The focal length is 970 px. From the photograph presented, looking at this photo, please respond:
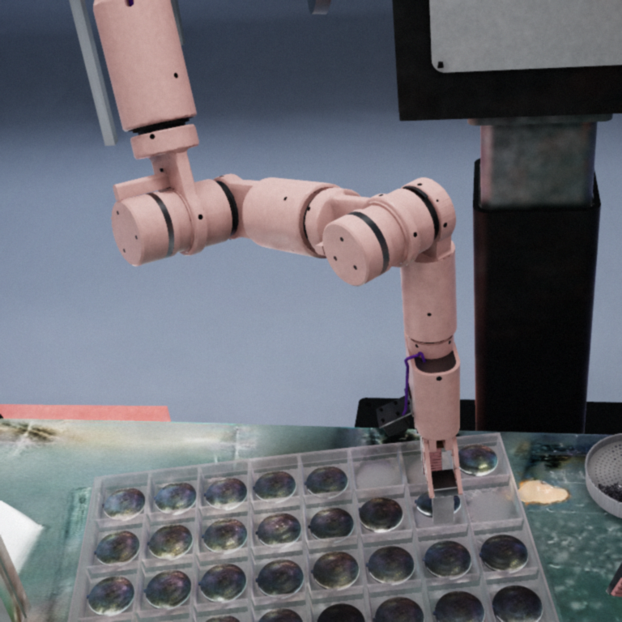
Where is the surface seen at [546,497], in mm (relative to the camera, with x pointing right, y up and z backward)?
(243, -193, -1001)

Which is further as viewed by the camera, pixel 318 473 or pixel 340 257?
pixel 318 473

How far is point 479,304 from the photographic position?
1.167m

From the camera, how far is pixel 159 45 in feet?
2.972

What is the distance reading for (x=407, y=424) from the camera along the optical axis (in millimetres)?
931

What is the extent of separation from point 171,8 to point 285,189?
0.712 ft

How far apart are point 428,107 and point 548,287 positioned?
27.1 centimetres

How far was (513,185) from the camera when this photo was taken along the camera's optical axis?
107.4cm

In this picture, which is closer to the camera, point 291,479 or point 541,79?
point 541,79

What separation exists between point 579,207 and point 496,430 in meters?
0.339

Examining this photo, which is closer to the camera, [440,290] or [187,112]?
[440,290]

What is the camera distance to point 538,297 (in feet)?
3.751

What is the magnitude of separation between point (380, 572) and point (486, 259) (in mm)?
391

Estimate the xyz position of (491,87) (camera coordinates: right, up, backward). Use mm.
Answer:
(184, 228, -986)

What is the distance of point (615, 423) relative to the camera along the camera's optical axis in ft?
5.300

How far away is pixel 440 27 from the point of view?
0.955 metres

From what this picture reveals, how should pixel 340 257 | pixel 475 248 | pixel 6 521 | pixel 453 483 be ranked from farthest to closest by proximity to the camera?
pixel 475 248 → pixel 6 521 → pixel 453 483 → pixel 340 257

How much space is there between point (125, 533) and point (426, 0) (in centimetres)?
61.9

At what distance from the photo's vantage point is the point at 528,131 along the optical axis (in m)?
1.035

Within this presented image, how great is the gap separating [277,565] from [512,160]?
1.629 feet

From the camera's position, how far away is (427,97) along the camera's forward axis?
1003 mm

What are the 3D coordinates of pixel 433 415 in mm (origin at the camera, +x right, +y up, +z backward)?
(112, -95, -883)

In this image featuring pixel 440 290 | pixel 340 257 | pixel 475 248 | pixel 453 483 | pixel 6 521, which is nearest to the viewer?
pixel 340 257
